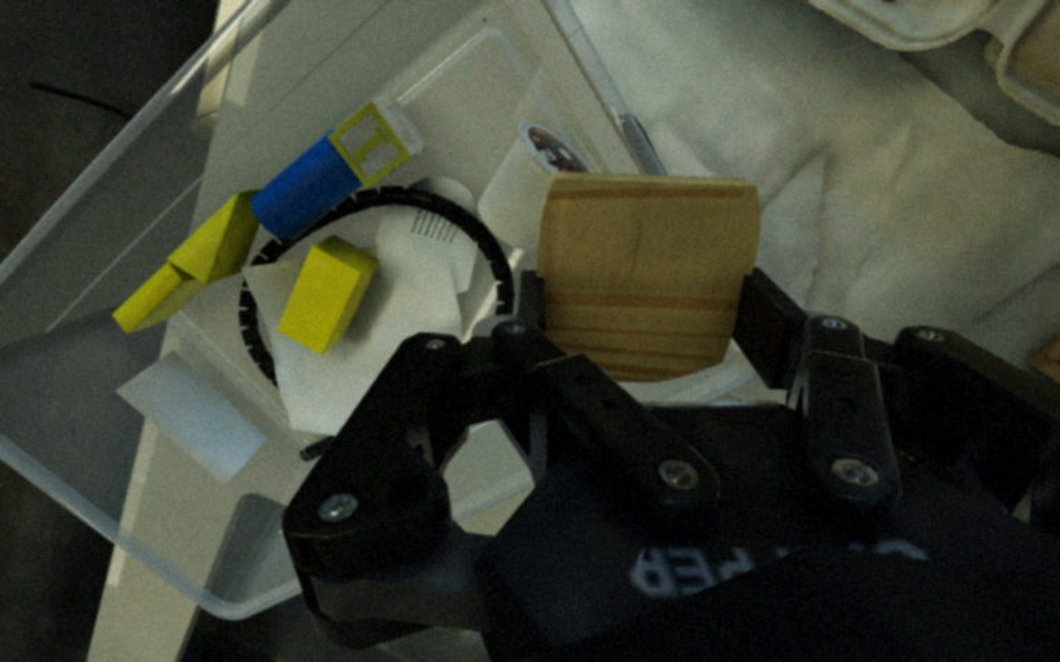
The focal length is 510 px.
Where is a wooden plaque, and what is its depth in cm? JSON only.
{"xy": [657, 254], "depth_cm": 14.9}
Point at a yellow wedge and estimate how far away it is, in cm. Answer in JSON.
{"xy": [233, 233], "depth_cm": 28.0}
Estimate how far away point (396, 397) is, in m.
0.098
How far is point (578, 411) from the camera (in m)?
0.086
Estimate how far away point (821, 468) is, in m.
0.074
